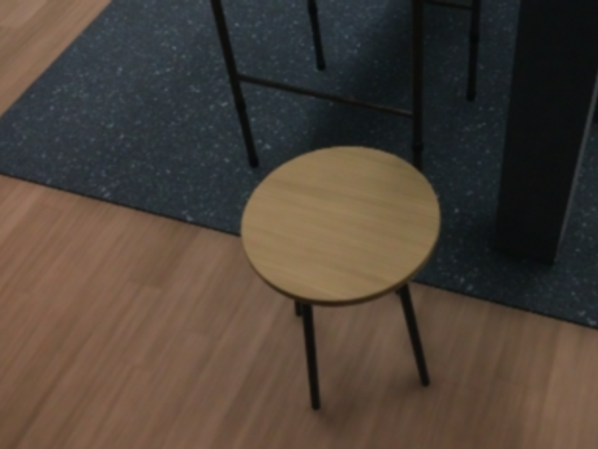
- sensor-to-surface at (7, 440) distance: 4.9 ft.
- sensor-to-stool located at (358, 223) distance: 3.8 ft.
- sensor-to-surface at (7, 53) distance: 8.0 ft.
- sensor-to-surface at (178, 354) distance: 5.2 ft.
